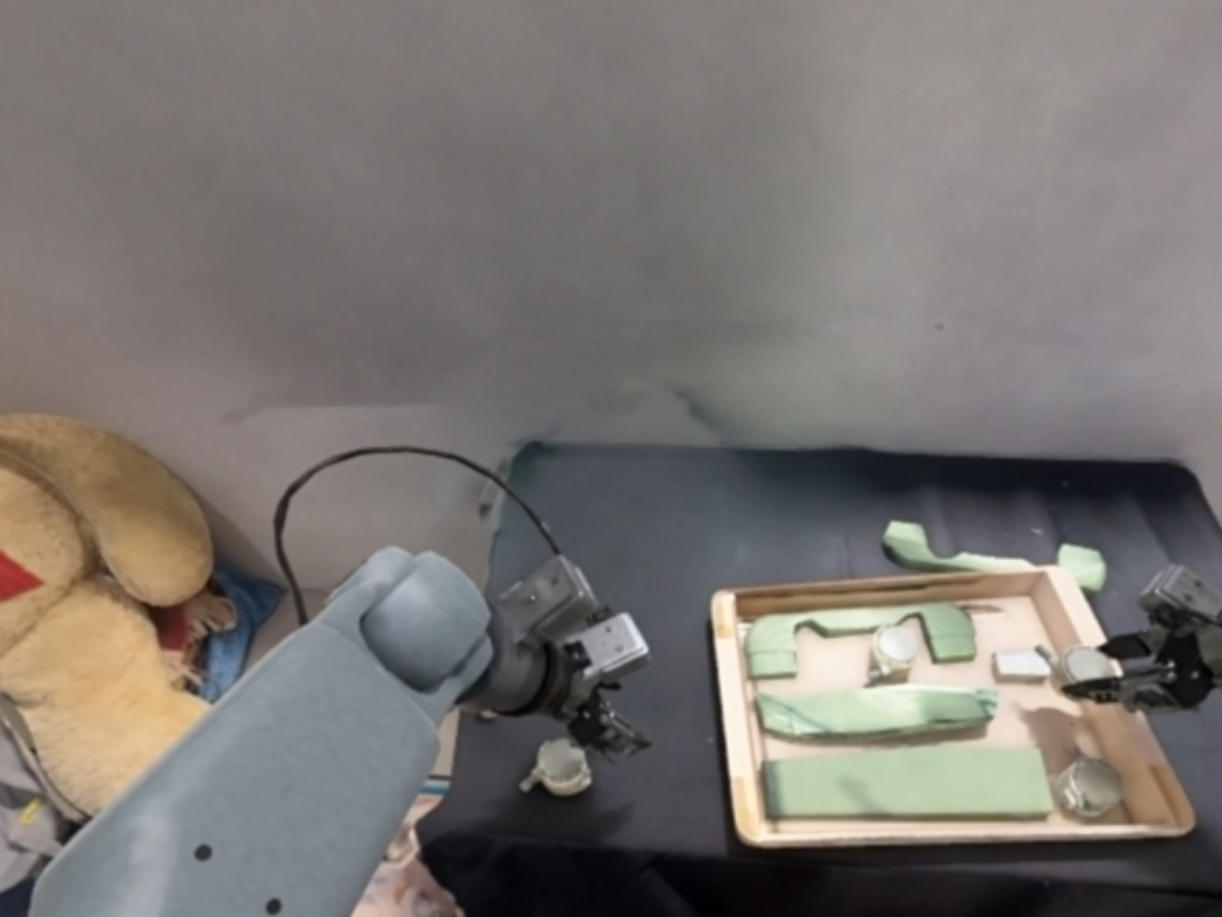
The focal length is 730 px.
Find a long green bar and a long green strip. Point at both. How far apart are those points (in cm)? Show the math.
Long green bar: pixel (1017, 778), depth ≈ 71.3 cm
Long green strip: pixel (842, 720), depth ≈ 74.8 cm
Offset in the image plane ≈ 16.7 cm
Depth offset = 74.8 - 71.3 = 3.5 cm
Total distance = √(offset in the image plane² + depth offset²) = √(16.7² + 3.5²) = 17.1 cm
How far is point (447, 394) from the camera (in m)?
1.015
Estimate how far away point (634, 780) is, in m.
0.746
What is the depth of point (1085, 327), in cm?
87.8
